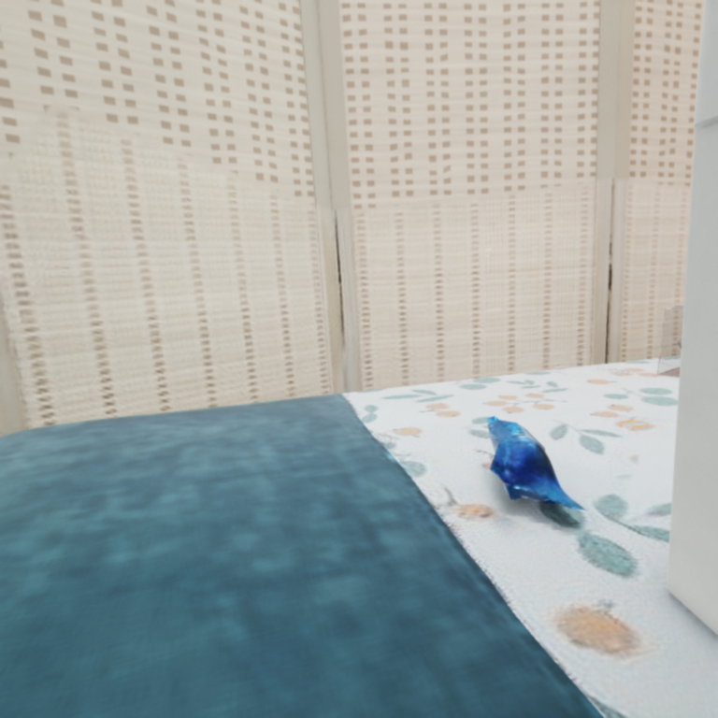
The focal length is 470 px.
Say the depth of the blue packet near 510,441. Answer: 28.0 centimeters.
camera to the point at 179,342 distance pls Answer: 65.1 centimeters.
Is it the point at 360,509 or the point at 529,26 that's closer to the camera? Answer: The point at 360,509.
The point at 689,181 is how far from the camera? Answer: 88.3 centimeters.
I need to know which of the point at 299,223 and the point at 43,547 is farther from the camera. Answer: The point at 299,223.
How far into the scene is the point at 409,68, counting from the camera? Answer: 76.4 centimeters.
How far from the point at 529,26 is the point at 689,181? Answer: 41.7 centimeters.
